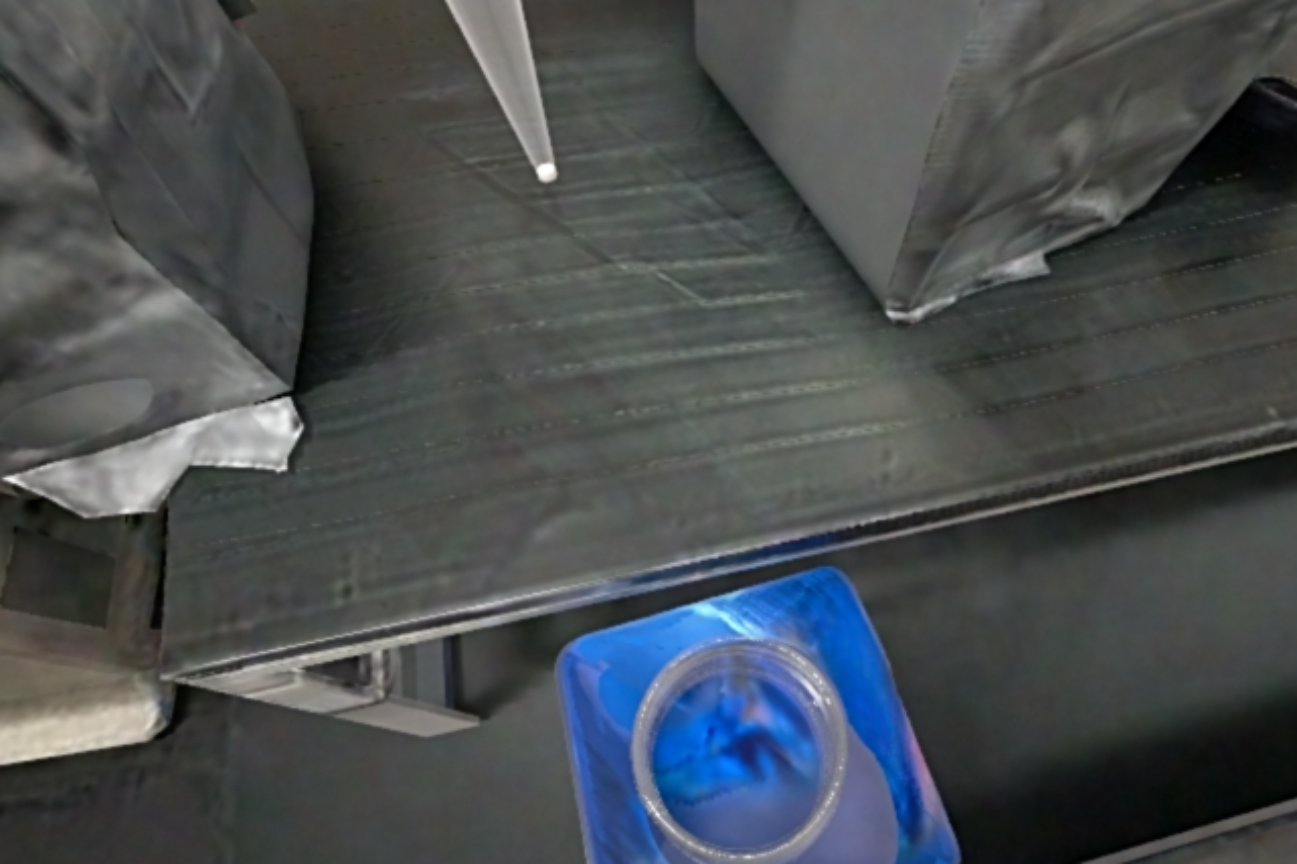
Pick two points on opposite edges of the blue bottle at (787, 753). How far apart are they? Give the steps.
Actual span ≈ 7.2 cm
Edges: (578, 814), (908, 719)
Span in the image = √((908 - 578)² + (814 - 719)²) = 343 px
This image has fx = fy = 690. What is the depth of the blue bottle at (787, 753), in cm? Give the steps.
Depth = focal length · actual span / span in the image = 690 · 7.2 / 343 = 14.5 cm
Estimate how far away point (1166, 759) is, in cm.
27.2
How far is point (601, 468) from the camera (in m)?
0.166
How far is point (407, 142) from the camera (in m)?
0.217
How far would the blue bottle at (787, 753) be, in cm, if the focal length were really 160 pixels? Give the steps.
Depth = focal length · actual span / span in the image = 160 · 7.2 / 343 = 3.4 cm
